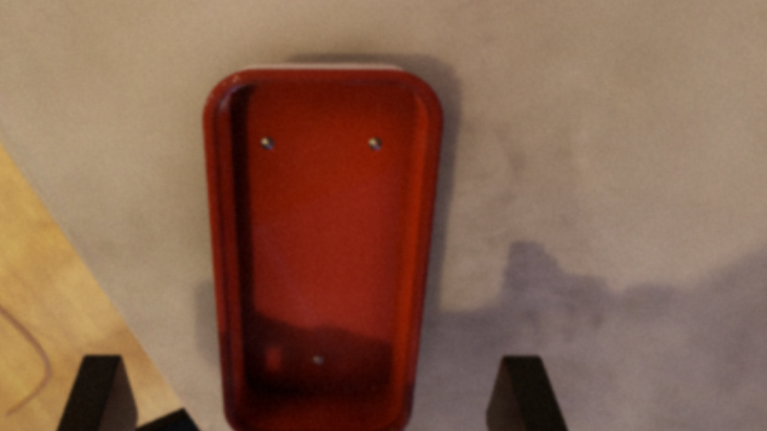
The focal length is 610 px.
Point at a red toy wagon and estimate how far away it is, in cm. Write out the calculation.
Pixel: (310, 267)
Endpoints: (220, 352), (420, 331)
Size in pixels = sqrt((420 - 220)**2 + (352 - 331)**2) = 201 px
Actual size ~ 4.9 cm
Depth = focal length * actual size / size in pixels = 610 * 4.9 / 201 = 14.9 cm
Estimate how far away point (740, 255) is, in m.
0.18
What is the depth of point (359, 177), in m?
0.15
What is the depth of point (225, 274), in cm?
14.0
